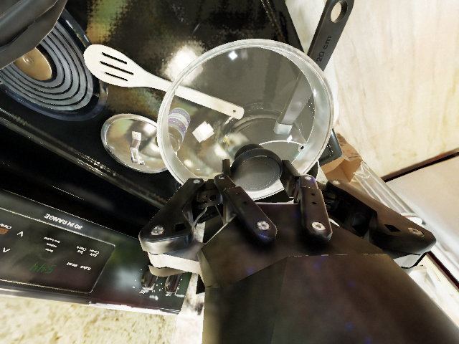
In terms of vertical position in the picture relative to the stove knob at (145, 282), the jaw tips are further up.
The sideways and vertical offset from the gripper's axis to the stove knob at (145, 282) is 24 cm left and 37 cm down.
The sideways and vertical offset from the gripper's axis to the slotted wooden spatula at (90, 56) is 27 cm left and 13 cm up.
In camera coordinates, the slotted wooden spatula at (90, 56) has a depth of 28 cm.
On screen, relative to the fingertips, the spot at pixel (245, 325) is lower.
